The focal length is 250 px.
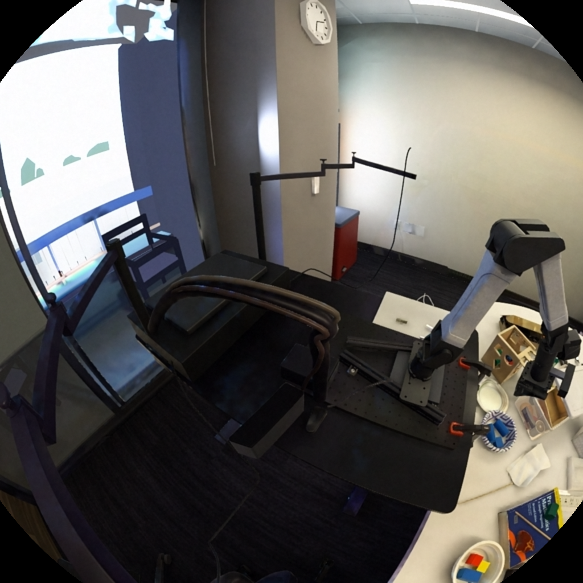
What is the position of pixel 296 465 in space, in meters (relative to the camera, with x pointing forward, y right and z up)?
(1.114, 0.029, -0.945)

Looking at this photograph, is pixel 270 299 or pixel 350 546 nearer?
pixel 270 299

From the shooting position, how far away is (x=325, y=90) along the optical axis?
3.739 ft

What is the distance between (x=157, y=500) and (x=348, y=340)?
1371mm

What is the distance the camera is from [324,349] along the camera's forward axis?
368mm

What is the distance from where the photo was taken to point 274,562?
66.0cm

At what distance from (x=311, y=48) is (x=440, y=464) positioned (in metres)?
1.798

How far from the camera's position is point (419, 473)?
366 millimetres

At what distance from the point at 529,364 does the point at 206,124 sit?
177.6 centimetres

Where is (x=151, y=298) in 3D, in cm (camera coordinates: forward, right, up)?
(69.8, -44.5, -2.1)

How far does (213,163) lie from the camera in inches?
50.81

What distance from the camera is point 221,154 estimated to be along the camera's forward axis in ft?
3.998

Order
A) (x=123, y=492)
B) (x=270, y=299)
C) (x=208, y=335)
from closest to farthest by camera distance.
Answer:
1. (x=270, y=299)
2. (x=208, y=335)
3. (x=123, y=492)

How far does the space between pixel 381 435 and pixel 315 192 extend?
1.312 metres

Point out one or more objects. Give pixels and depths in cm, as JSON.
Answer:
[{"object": "bundled cords", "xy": [308, 320], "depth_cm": 31.0}, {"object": "clear plastic bin", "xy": [525, 404], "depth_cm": 49.4}, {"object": "wooden shape sorter box", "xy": [506, 344], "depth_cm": 61.5}]

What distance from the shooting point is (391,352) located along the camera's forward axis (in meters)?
0.615

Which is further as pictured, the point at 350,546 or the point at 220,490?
the point at 220,490

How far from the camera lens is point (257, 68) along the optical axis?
0.822 metres
